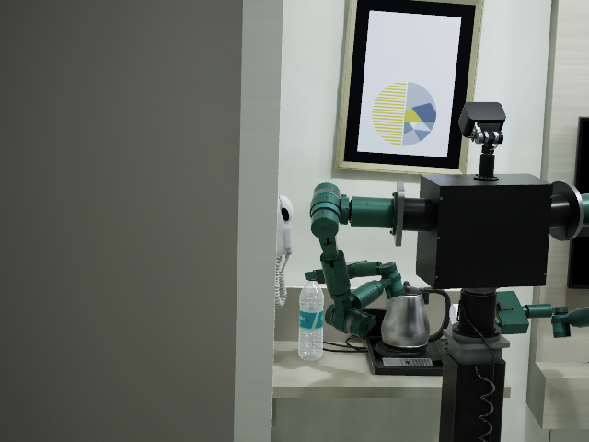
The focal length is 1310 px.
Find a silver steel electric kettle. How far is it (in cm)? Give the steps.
Pixel: (406, 314)
Edge pixels: (413, 350), (418, 288)
Size in the image = sqrt((418 - 413)^2 + (350 - 288)^2) = 62 px
Real size: about 19.9 cm
Depth = focal length * real size / size in the image = 1310 * 19.9 / 62 = 420.5 cm
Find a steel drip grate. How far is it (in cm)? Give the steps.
Pixel: (391, 362)
Edge pixels: (384, 362), (431, 362)
Size in the image = 431 - 384 = 47 px
Real size: about 15.1 cm
Depth = focal length * real size / size in the image = 1310 * 15.1 / 47 = 420.9 cm
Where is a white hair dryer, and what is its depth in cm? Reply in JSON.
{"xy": [285, 208], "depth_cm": 396.8}
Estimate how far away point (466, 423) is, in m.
3.63
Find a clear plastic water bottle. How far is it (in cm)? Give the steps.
Pixel: (313, 328)
Edge pixels: (299, 319), (322, 320)
Size in the image = sqrt((322 - 299)^2 + (320 - 319)^2) = 23 px
Real size: about 7.4 cm
Depth = focal length * real size / size in the image = 1310 * 7.4 / 23 = 421.5 cm
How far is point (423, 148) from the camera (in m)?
4.27
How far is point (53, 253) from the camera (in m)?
3.18
